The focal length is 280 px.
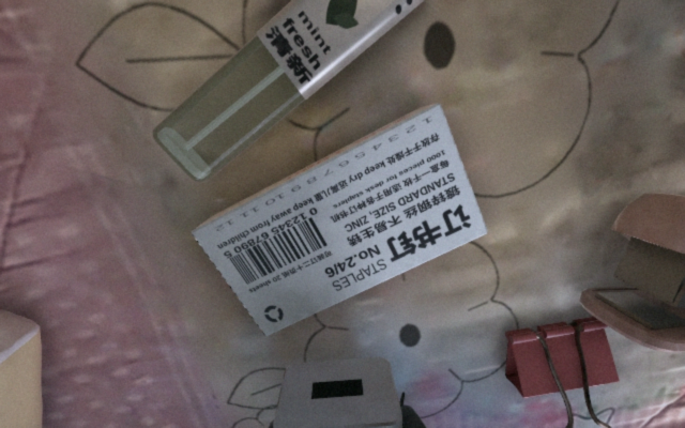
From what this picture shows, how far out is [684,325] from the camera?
7.7 centimetres

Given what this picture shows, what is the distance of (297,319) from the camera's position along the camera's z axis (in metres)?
0.080

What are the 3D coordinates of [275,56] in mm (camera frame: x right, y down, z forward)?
(-15, -36, 65)

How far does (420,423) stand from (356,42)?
0.318 ft

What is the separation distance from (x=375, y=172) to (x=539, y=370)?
9.2 centimetres

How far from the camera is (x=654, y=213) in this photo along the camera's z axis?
2.99 inches

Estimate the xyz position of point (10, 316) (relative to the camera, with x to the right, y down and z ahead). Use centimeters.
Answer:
(-10.3, 3.2, 8.7)

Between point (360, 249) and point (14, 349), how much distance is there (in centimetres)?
10.2

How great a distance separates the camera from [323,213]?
0.071 metres

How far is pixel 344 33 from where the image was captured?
2.53 inches

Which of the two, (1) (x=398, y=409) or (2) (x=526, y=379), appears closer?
(1) (x=398, y=409)

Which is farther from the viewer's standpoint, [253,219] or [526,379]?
[526,379]

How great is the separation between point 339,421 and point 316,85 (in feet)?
0.262

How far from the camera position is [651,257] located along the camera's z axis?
8.0 cm

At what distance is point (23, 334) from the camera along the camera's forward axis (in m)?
0.083

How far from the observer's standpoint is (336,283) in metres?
0.077

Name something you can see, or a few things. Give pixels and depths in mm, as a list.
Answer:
- small rectangular container [218, 110]: 68 mm
- pink binder clip [577, 354]: 97 mm
